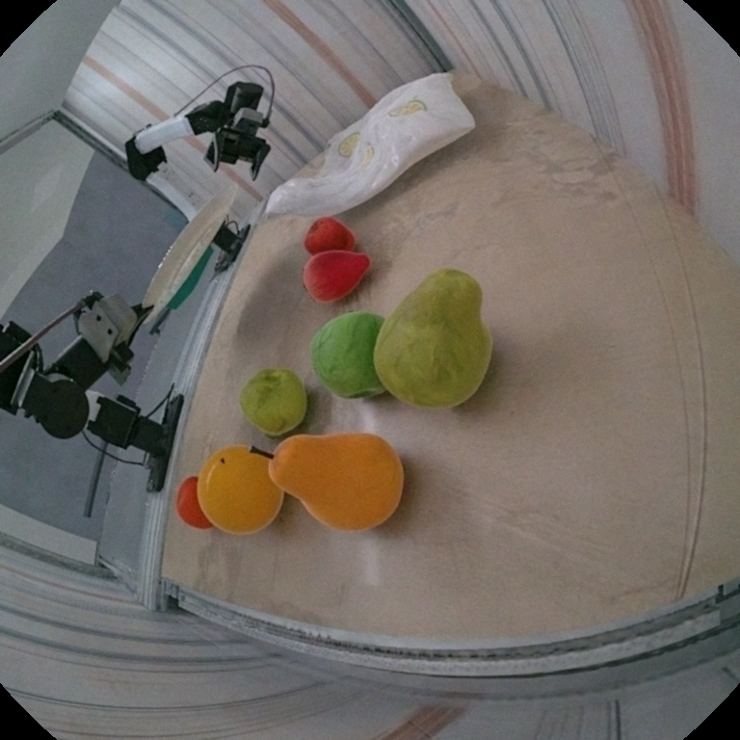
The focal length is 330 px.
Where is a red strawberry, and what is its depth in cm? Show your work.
Pixel: (329, 275)
Edges: (302, 276), (363, 276)
Apparent span = 363 - 302 = 61 px
Actual span: about 6.6 cm
Depth = focal length * actual span / apparent span = 330 * 6.6 / 61 = 35.7 cm
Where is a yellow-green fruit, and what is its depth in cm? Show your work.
Pixel: (269, 394)
Edges: (252, 377), (298, 423)
Apparent span = sqrt((298 - 252)^2 + (423 - 377)^2) = 65 px
Actual span: about 6.1 cm
Depth = focal length * actual span / apparent span = 330 * 6.1 / 65 = 31.0 cm
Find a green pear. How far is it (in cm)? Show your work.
Pixel: (436, 358)
Edges: (391, 392), (482, 301)
Apparent span = sqrt((482 - 391)^2 + (392 - 301)^2) = 129 px
Actual span: about 7.4 cm
Depth = focal length * actual span / apparent span = 330 * 7.4 / 129 = 18.9 cm
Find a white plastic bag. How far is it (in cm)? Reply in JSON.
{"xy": [427, 116], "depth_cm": 33.3}
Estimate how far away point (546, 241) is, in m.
0.230
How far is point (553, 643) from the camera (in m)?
0.126
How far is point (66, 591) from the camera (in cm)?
27.0
